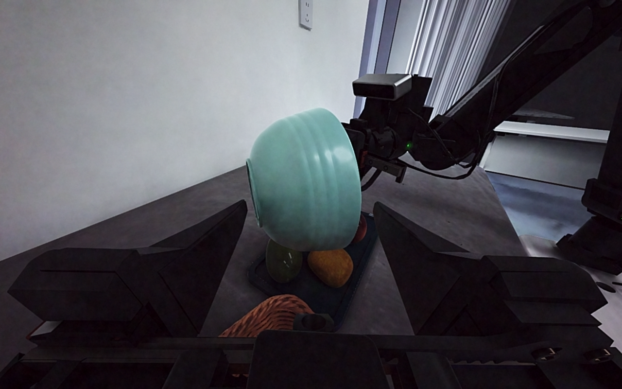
The direct distance between the point at <228, 224> and the teal bowl at <305, 177> works out to 5 cm.
Straight-line distance, the golden yellow fruit at <330, 268> to the point at <151, 310>: 22 cm.
The direct distance between the point at <30, 238> and the point at <456, 272> works out to 61 cm.
The direct distance between the point at <587, 262> and the point at <159, 104> works out to 91 cm.
